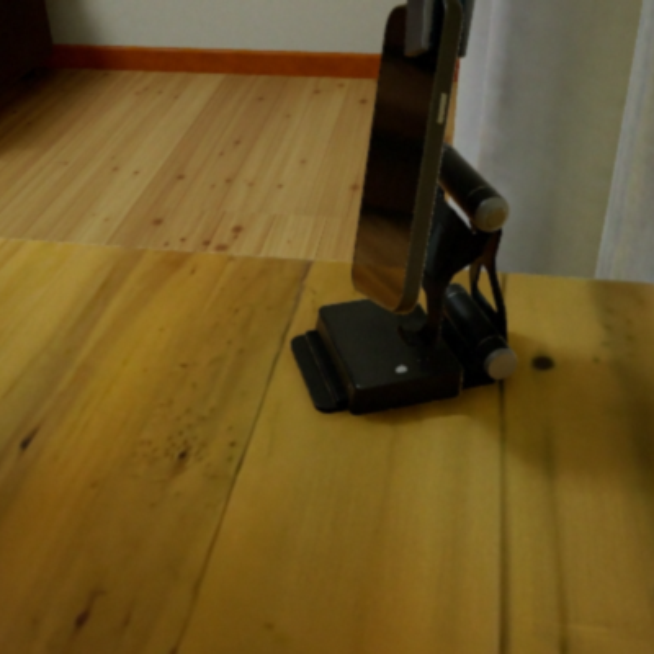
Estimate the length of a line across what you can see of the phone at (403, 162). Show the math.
Real span ≈ 13.7 cm
Endpoints: (383, 307), (419, 55)
Apparent span = √((419 - 383)² + (307 - 55)²) = 255 px
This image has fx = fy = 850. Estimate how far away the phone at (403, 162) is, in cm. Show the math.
Depth = focal length · real span / apparent span = 850 · 13.7 / 255 = 45.7 cm
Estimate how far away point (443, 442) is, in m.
0.50
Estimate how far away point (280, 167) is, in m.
2.15
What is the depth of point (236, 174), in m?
2.12
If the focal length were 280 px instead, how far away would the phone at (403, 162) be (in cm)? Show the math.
Depth = focal length · real span / apparent span = 280 · 13.7 / 255 = 15.0 cm
